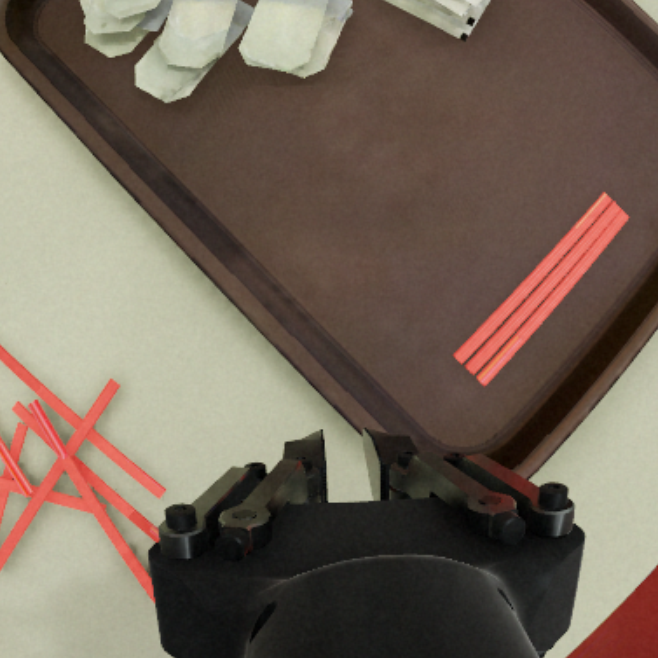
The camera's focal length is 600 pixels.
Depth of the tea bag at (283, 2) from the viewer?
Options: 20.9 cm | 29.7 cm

29.7 cm

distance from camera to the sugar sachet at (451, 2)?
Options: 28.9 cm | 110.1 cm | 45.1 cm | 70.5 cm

28.9 cm

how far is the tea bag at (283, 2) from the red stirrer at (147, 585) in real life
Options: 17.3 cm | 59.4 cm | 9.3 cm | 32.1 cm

32.1 cm

